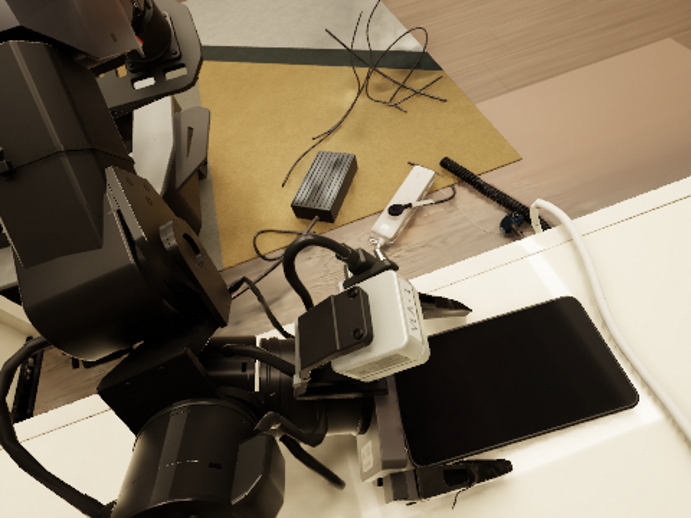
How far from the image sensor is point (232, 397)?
19.8cm

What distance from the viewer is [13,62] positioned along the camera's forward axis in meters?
0.175

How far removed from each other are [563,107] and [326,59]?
0.779 metres

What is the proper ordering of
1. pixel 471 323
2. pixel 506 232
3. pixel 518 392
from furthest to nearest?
pixel 506 232, pixel 471 323, pixel 518 392

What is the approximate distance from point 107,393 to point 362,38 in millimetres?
1507

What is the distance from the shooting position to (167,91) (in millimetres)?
606

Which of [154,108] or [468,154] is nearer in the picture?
[154,108]

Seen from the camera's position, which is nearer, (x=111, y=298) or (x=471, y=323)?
(x=111, y=298)

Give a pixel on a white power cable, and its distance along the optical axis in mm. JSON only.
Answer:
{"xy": [615, 330], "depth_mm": 279}

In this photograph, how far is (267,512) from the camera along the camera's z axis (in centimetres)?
15.7

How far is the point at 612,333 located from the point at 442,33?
1359 mm

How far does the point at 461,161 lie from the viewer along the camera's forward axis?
3.275 feet

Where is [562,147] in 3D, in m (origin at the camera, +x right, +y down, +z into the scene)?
(0.534, -0.274, 0.969)

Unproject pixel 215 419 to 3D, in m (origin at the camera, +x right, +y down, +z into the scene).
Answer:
(-0.057, 0.070, 0.181)

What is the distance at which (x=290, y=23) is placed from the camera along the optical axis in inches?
62.41

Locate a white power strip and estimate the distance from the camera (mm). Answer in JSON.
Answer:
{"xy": [385, 229], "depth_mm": 893}

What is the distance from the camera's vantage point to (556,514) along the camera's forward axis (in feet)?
0.771

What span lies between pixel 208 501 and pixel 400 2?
1.771m

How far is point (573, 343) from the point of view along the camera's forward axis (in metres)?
0.280
